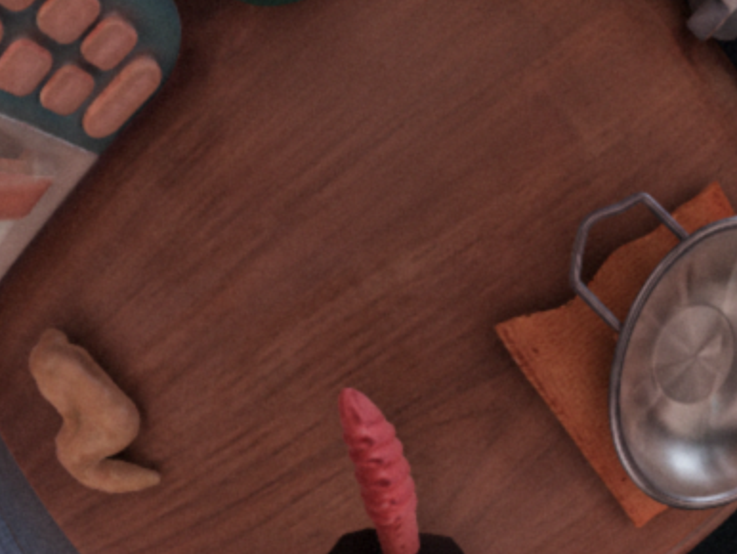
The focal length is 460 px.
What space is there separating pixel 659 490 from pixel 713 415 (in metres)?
0.048

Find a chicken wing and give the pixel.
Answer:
(81, 394)

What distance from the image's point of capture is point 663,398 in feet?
0.456

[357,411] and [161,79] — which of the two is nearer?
[357,411]

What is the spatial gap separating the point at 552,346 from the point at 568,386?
16 mm

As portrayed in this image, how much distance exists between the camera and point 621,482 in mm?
143

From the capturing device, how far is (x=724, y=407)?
0.134 metres

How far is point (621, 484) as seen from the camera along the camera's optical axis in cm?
14.3

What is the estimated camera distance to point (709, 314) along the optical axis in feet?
0.445

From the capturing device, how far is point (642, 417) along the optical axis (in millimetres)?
136

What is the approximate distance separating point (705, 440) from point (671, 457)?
0.018 m

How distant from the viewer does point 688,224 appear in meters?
0.136

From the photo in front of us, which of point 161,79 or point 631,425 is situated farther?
point 161,79

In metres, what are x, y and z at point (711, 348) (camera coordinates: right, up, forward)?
(0.126, -0.030, 0.136)

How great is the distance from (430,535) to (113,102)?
0.174 meters

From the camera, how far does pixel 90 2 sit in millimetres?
98

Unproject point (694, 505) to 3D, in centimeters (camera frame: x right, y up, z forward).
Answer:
(10.2, -7.9, 11.1)

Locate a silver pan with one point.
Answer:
(734, 329)
